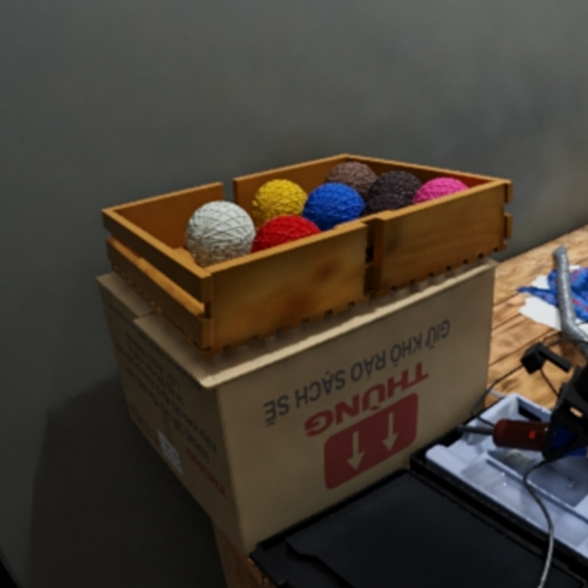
Is it the case that the surface at (479,148) is closer to the camera than the surface at (319,134)?
No.

Is it the case that the surface at (273,326) is closer to the camera than the surface at (162,527)?
Yes.

Is it the case that the surface at (398,450) is closer to the camera than the surface at (228,64)?
Yes.

How far is the surface at (324,19) from me, looking through this camera? (Unit: inches) Roughly is fine. Tell me briefly.
39 inches from the camera.

Can you estimate how far the surface at (273,326) is from the surface at (398,450)? (Unit: inches) Roughly is fine. Tell me briefly.
Close to 11 inches.

